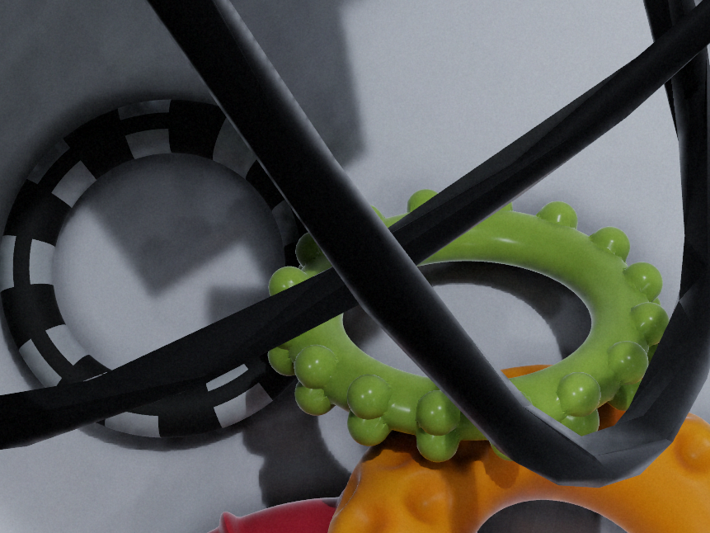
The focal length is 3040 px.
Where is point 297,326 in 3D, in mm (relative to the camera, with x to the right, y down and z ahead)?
(-6, 6, 315)

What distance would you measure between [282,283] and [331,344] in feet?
0.06

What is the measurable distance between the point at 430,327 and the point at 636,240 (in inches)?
11.37

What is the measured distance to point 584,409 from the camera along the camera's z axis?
487 millimetres

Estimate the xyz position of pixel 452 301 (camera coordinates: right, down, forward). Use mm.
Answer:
(17, 6, 541)

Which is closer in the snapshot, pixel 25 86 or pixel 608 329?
pixel 608 329

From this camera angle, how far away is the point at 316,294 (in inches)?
12.47

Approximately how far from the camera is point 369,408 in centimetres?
48.6

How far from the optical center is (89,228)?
0.55 metres

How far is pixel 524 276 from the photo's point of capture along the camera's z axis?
21.28 inches

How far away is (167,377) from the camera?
307mm

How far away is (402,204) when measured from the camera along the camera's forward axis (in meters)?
0.54

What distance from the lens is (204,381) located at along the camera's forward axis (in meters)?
0.31

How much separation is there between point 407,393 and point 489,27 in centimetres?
8.9

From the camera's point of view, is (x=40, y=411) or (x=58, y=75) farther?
(x=58, y=75)

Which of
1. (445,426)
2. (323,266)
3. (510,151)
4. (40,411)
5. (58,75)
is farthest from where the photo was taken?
(58,75)

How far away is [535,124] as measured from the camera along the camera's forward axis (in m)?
0.55

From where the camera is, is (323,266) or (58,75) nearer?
(323,266)

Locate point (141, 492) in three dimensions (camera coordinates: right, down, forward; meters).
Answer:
(-0.038, 0.040, 0.539)

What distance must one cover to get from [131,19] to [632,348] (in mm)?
120

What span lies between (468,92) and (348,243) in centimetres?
30.4

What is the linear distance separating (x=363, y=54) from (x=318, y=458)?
7.4cm

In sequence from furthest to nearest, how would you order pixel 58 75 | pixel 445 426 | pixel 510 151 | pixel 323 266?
1. pixel 58 75
2. pixel 323 266
3. pixel 445 426
4. pixel 510 151
